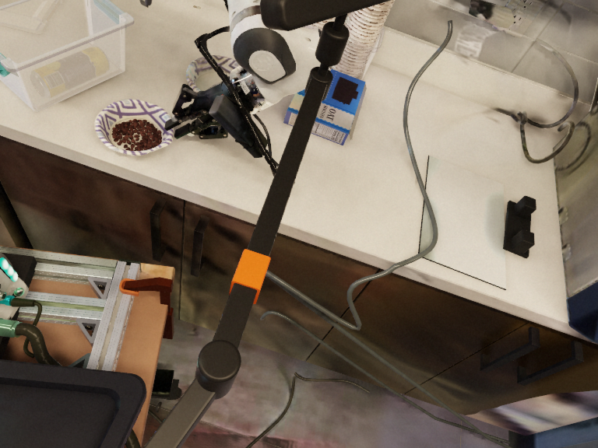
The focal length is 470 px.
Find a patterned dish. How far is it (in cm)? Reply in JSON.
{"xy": [156, 118], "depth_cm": 97.7}
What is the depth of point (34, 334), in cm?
68.7
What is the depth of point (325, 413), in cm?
159.5
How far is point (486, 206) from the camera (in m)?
1.07
